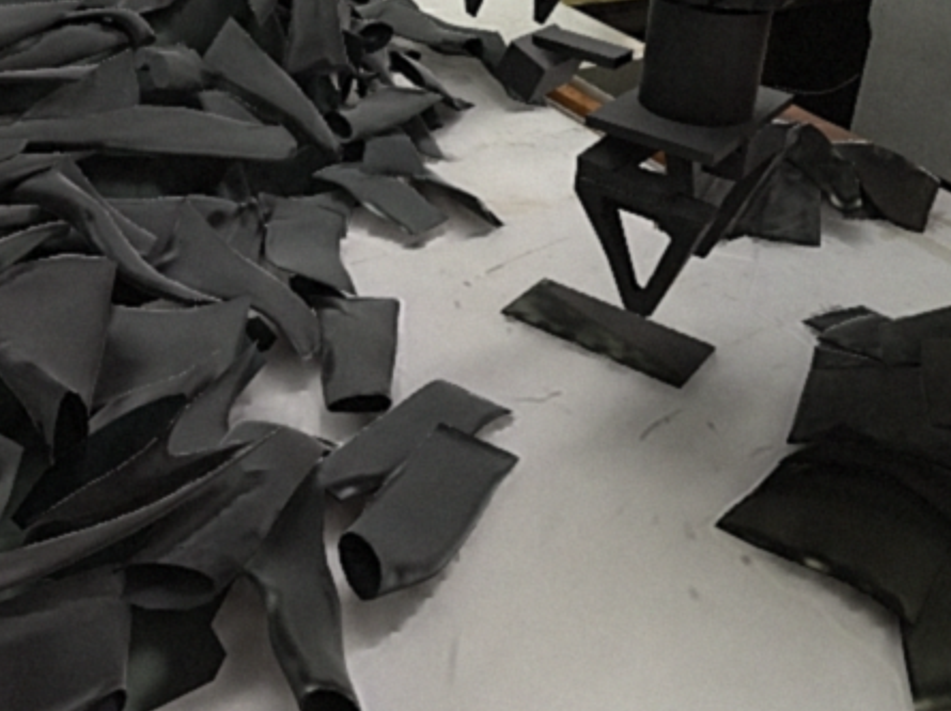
### How far should the jaws open to grab the grey sleeve located at 460,490?
around 4.1 cm

### Say which is nearer to the lens: the grey sleeve located at 460,490 or the flat black strip located at 584,314.
the grey sleeve

